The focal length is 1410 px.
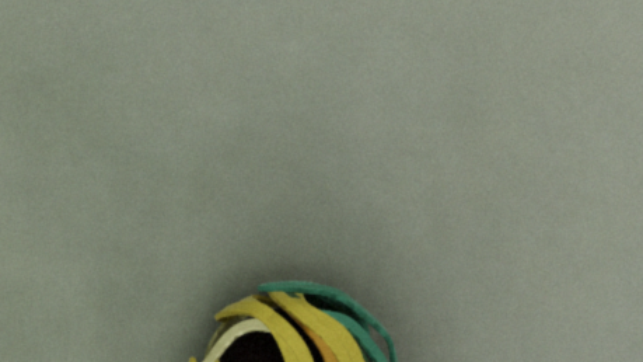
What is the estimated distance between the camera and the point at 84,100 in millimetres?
244

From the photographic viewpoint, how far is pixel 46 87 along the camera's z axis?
9.63 inches

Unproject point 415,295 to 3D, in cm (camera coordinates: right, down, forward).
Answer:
(1.6, 1.9, 24.2)

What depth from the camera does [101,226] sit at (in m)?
0.245

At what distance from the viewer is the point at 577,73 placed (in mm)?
238

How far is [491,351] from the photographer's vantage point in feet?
0.794

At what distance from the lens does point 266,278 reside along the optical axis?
0.244 metres

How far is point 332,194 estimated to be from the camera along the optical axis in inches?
9.53

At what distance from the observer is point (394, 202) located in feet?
0.792

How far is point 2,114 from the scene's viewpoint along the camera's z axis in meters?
0.245

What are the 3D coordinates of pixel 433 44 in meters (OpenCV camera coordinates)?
(0.019, -0.023, 0.239)

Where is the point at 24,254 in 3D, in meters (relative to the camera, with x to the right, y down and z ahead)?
(-0.052, 0.013, 0.247)

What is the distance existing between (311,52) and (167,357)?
58 mm
